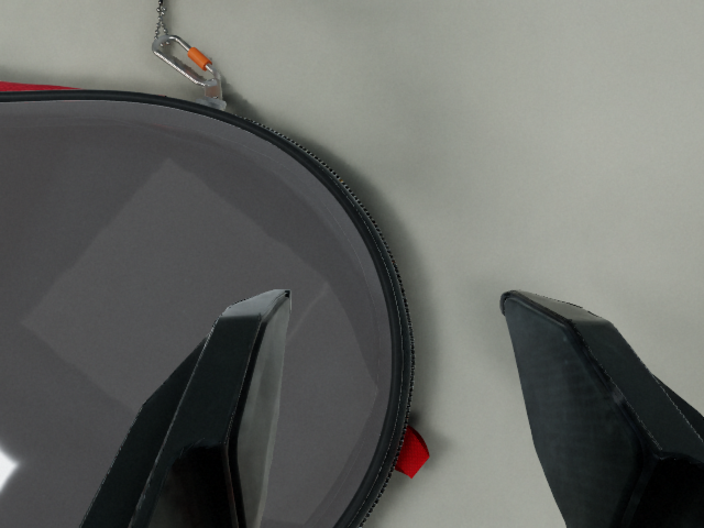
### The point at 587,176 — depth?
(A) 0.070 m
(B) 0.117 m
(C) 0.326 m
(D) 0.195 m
(D)

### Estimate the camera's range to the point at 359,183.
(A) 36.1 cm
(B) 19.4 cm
(B)

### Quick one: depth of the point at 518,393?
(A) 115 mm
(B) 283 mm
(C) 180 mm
(C)

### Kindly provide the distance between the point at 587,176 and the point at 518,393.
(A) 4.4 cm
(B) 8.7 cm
(B)

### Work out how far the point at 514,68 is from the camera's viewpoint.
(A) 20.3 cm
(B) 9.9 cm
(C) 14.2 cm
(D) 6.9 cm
(A)

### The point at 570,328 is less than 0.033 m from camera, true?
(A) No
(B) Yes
(A)

